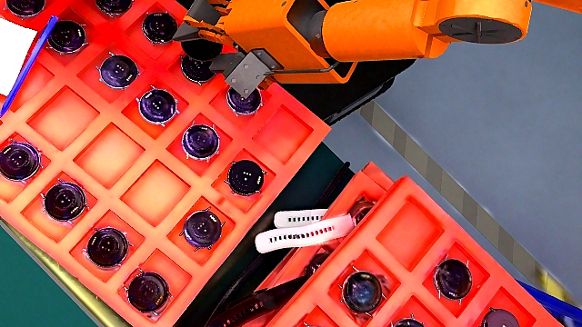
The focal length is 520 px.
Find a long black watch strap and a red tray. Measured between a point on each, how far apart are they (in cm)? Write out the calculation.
Long black watch strap: at (285, 291), depth: about 53.9 cm
Red tray: at (398, 236), depth: about 56.6 cm
Gap in the image plane: about 13.4 cm
Depth gap = 56.6 - 53.9 = 2.7 cm
Distance = sqrt(gap in the image plane^2 + depth gap^2) = sqrt(13.4^2 + 2.7^2) = 13.7 cm
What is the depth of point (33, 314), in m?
0.277
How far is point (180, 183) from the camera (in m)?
0.617
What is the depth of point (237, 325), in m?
0.525
